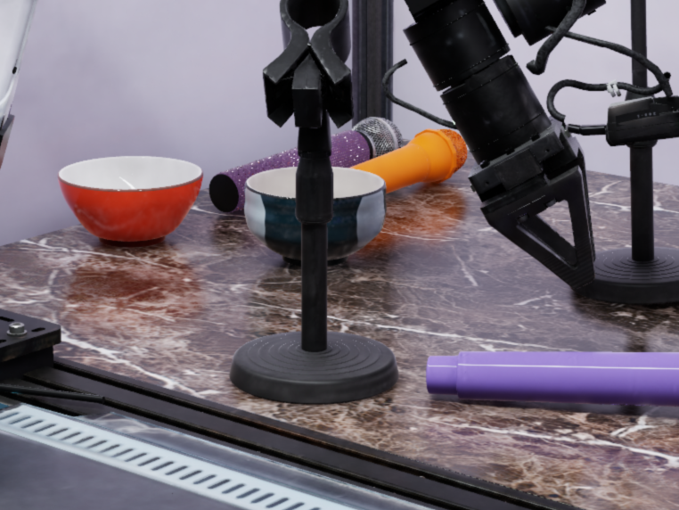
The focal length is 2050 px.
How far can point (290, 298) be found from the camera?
1537 mm

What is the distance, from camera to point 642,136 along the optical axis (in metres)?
1.35

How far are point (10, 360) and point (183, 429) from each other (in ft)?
0.51

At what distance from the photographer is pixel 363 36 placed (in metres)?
2.09

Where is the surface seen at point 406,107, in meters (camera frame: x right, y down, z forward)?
(0.046, -0.100, 1.387)

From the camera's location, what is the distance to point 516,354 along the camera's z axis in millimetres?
1307

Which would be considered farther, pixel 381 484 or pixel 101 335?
pixel 101 335

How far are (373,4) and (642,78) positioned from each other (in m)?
0.59

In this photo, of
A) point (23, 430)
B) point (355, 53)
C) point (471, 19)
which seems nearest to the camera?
point (23, 430)

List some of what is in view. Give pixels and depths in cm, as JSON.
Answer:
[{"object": "orange microphone", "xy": [414, 164], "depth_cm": 183.4}, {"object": "black microphone stand", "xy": [317, 72], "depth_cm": 126.1}]

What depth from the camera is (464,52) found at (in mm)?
1348

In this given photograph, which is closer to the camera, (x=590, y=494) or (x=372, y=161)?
(x=590, y=494)

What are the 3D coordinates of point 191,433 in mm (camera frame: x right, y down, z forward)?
(-91, 110, 1258)

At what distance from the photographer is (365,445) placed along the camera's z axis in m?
1.24

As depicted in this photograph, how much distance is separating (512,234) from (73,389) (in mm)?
305

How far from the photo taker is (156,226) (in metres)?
1.65

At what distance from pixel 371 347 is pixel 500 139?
16.3 cm

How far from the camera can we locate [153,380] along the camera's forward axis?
1.35 m
